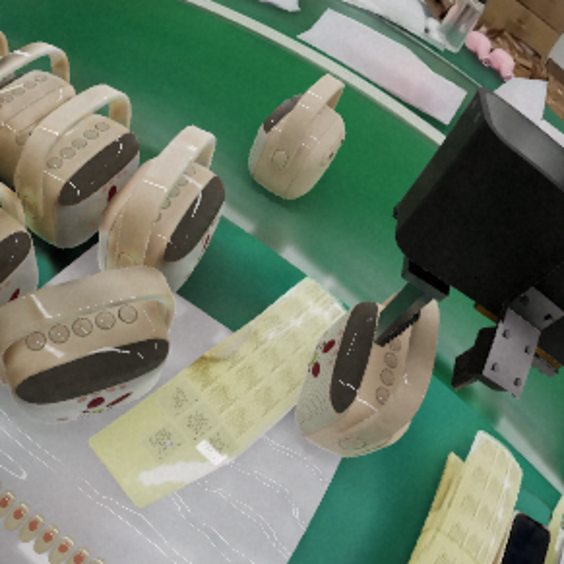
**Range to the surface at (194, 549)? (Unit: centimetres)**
27

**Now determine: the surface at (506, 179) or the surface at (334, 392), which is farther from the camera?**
surface at (334, 392)

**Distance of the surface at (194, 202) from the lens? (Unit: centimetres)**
31

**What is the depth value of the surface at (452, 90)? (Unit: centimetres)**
71

